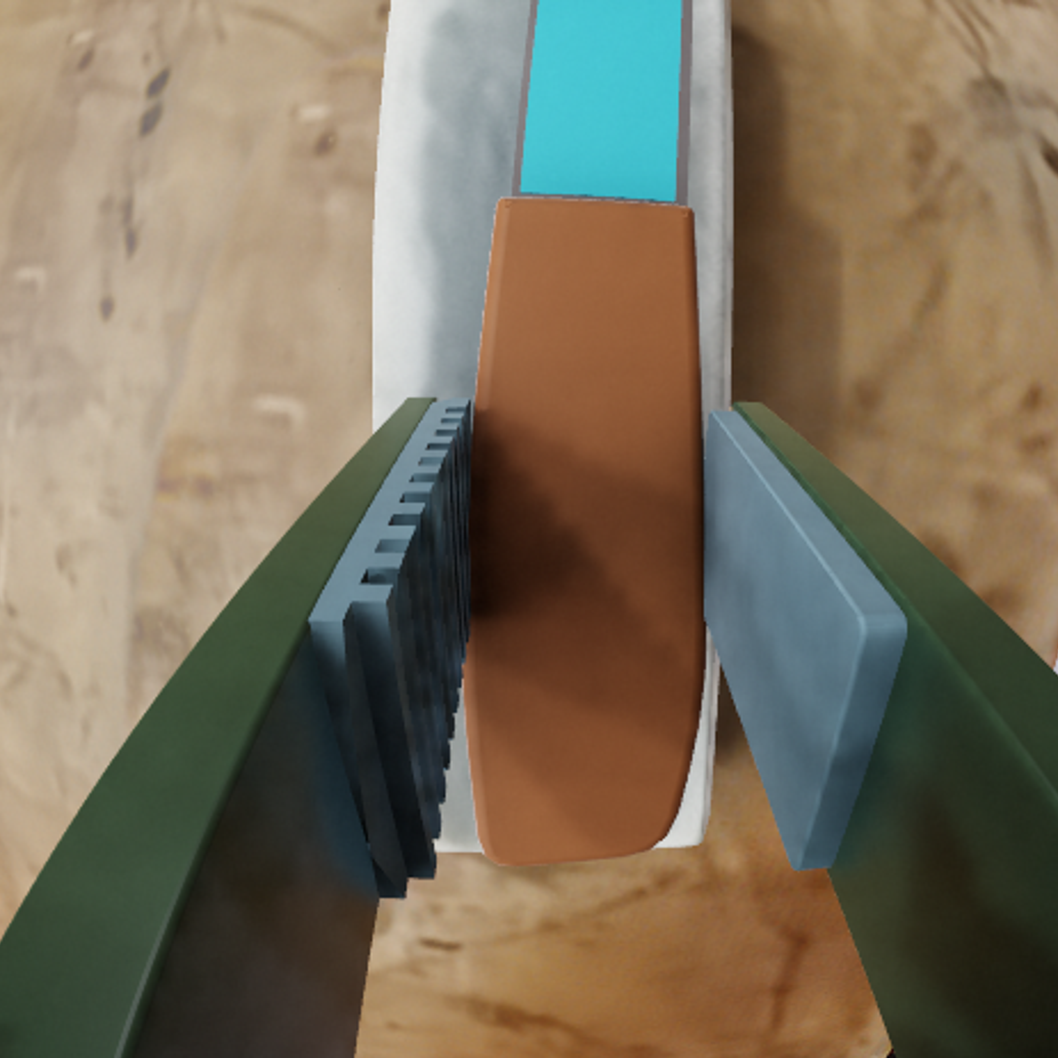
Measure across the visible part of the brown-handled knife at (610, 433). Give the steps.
Physical span ≈ 2.6 cm
Endpoints: (471, 433), (703, 433)
Span in the image = 703 - 471 = 232 px
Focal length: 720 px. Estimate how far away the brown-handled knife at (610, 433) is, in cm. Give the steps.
Depth = focal length · physical span / span in the image = 720 · 2.6 / 232 = 8.1 cm
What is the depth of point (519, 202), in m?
0.073
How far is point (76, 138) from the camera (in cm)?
12.0
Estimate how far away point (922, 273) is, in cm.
14.6
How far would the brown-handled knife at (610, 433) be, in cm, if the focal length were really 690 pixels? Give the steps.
Depth = focal length · physical span / span in the image = 690 · 2.6 / 232 = 7.7 cm
